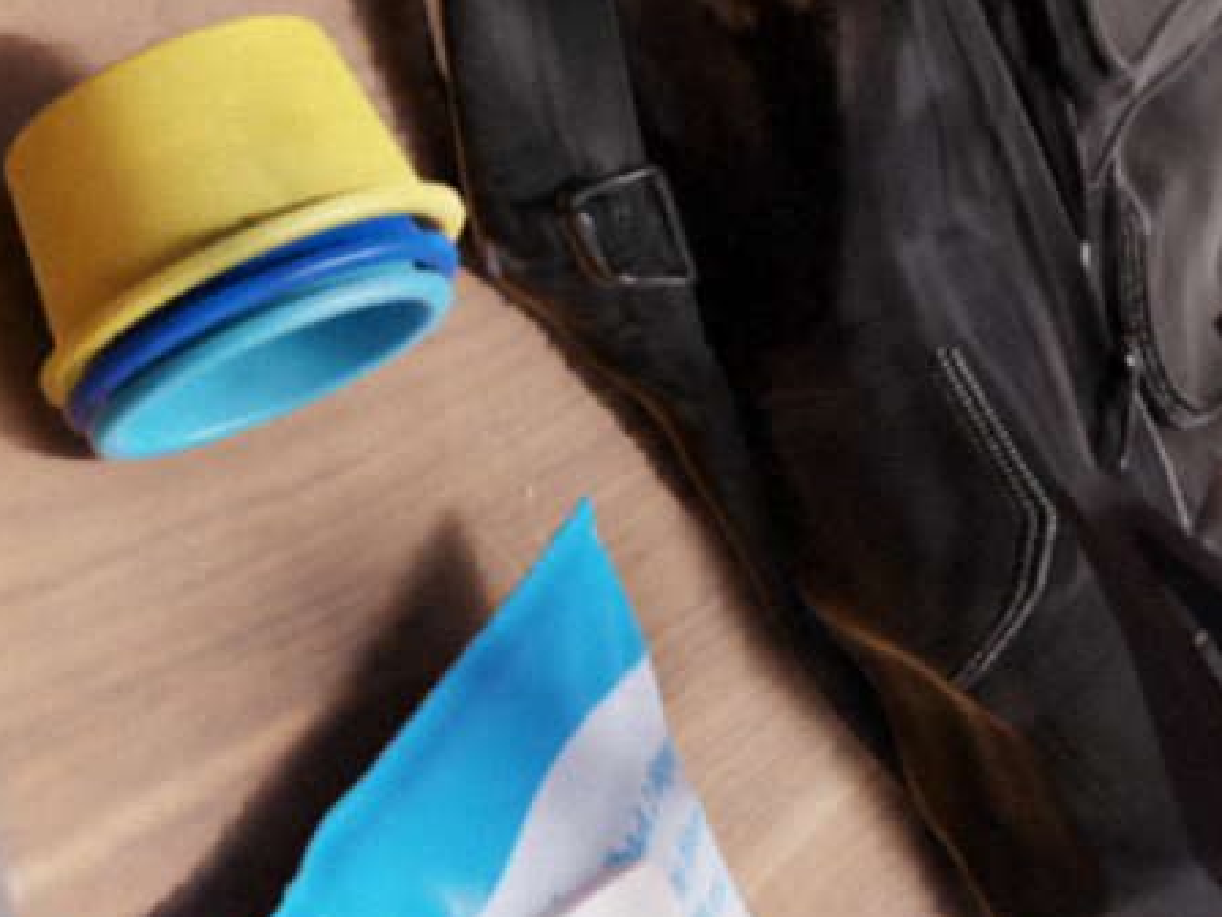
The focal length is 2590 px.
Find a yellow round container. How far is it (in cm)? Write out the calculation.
Pixel: (110, 230)
Opposite edges: (30, 259), (373, 112)
Size in the image = √((373 - 30)² + (259 - 112)²) = 373 px
Actual size ≈ 7.0 cm
Distance from the camera = focal length · actual size / size in the image = 2590 · 7.0 / 373 = 48.6 cm
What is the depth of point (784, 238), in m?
0.68
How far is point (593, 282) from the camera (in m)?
0.67
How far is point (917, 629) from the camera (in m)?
0.72
